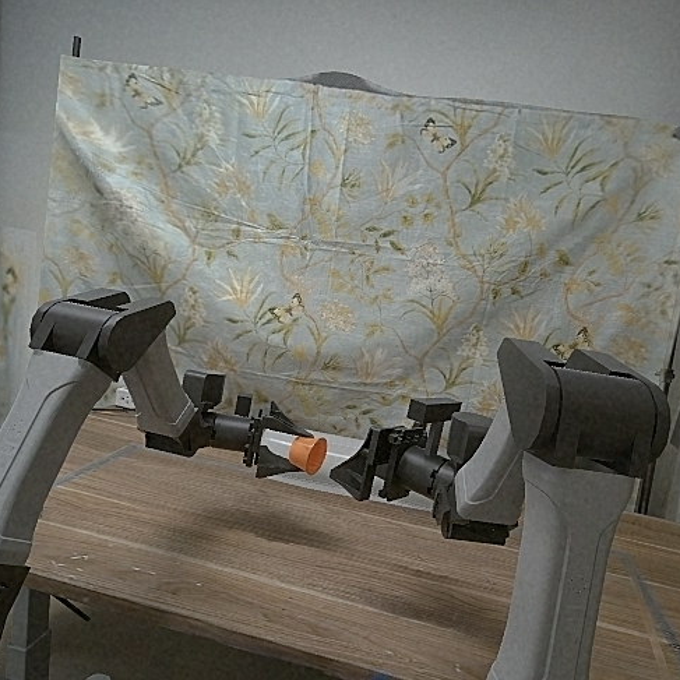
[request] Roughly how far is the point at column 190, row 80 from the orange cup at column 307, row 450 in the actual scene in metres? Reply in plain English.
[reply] Best guess: 0.98 meters.
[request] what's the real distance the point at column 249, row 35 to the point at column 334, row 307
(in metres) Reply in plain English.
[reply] They're about 1.34 meters apart.
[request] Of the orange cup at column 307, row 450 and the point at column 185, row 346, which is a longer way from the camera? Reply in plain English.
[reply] My answer is the point at column 185, row 346.
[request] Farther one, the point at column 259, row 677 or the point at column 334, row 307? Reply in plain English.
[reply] The point at column 259, row 677 is the farther one.
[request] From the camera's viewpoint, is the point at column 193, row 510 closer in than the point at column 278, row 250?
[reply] Yes.
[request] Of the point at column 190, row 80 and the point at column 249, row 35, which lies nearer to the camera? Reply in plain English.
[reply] The point at column 190, row 80.
